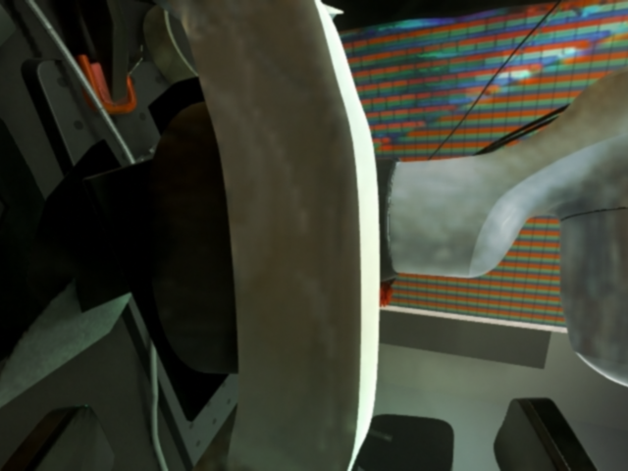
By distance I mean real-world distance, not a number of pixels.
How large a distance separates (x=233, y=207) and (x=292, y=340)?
0.130 feet

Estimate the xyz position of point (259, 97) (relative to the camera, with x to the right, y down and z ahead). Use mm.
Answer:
(-13, -33, 83)

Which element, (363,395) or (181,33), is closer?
(363,395)

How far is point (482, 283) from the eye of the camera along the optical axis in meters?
1.132

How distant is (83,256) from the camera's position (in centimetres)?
19.0

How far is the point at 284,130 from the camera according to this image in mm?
81

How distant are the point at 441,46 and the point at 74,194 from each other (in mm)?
983

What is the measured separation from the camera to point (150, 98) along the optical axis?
0.279 m

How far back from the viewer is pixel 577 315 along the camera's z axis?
24.9 cm

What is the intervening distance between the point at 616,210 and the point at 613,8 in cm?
84.3

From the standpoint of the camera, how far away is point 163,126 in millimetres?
171

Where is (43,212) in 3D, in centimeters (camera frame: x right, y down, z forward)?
(-13.7, -1.2, 18.4)

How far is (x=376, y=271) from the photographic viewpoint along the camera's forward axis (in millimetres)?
86

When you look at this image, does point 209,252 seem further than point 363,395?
Yes

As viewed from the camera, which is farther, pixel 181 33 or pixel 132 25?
pixel 181 33

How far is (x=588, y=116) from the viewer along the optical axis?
9.71 inches

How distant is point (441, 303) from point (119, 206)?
49.72 inches
